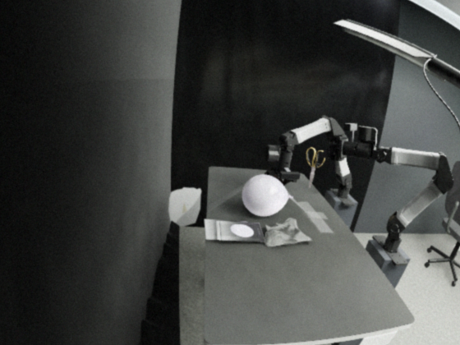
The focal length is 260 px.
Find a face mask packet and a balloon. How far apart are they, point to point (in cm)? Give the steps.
Face mask packet: at (249, 233), depth ≈ 91.9 cm
Balloon: at (270, 197), depth ≈ 98.5 cm
Difference across the image ≈ 15.4 cm
Depth difference = 98.5 - 91.9 = 6.6 cm
Total distance = √(difference across the image² + depth difference²) = √(15.4² + 6.6²) = 16.8 cm
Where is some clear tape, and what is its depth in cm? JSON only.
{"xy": [319, 223], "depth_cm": 106.3}
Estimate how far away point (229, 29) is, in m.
1.73
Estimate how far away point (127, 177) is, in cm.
100.2
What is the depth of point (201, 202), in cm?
239.7
